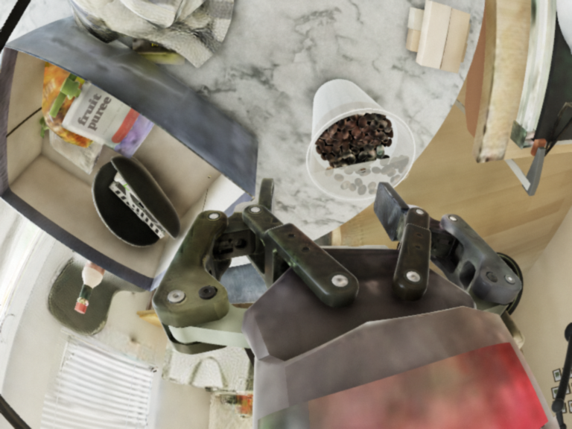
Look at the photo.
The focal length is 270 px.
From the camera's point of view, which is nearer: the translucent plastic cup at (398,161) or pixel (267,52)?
the translucent plastic cup at (398,161)
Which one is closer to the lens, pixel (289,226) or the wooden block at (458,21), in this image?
pixel (289,226)
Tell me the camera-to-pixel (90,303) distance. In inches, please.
49.9 in
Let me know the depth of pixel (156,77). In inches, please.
9.1 in
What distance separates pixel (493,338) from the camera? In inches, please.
1.4 in
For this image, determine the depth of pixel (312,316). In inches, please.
2.8 in
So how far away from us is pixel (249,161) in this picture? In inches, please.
11.1 in
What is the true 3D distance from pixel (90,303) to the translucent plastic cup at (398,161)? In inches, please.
70.2 in
